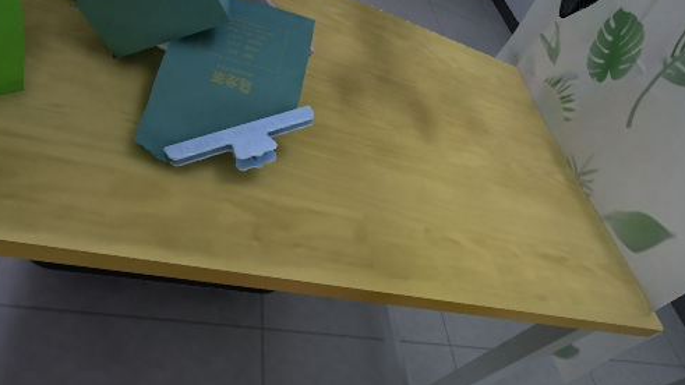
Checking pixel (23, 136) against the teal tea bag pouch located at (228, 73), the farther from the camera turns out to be the teal tea bag pouch located at (228, 73).
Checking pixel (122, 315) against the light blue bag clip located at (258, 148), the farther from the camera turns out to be pixel (122, 315).
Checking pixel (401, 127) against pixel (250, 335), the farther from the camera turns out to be pixel (250, 335).
